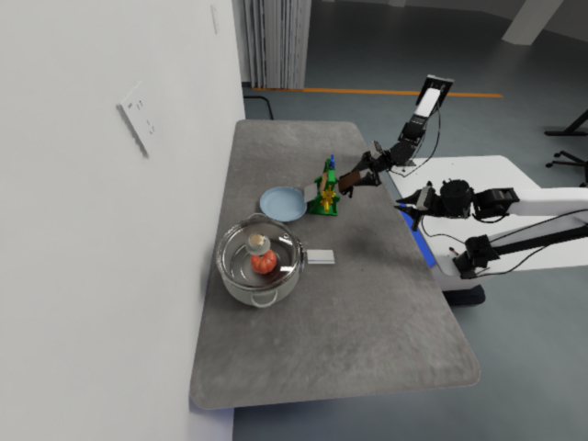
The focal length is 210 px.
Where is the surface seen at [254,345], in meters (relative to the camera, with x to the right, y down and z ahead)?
(-0.110, 0.344, 0.588)

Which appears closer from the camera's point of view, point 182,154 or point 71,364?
point 71,364

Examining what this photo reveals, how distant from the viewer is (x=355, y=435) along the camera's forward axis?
40.63 inches

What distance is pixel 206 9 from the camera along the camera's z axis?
0.769 m

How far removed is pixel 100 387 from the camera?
264mm

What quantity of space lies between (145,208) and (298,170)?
78.8cm

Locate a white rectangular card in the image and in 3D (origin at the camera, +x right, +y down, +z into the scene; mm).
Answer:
(323,256), at (107, 130, 768)

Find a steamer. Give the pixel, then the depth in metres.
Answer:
[259,299], 0.583 metres

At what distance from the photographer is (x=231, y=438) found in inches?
39.28

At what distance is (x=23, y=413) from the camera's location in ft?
0.601

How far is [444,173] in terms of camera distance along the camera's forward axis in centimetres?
110.6

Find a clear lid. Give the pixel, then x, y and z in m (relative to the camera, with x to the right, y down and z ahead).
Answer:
[262, 242], at (-0.085, 0.058, 0.571)

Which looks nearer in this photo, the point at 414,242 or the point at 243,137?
the point at 414,242

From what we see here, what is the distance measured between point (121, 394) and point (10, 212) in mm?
278

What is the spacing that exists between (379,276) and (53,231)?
77.3 cm

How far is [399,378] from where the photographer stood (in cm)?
56.1

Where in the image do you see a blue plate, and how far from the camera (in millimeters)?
(274,206), 905 millimeters

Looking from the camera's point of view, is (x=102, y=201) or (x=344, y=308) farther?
(x=344, y=308)

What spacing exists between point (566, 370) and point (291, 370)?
5.968ft

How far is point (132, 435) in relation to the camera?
0.320 m

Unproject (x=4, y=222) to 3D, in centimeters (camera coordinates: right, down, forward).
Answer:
(-23.5, 0.2, 17.4)
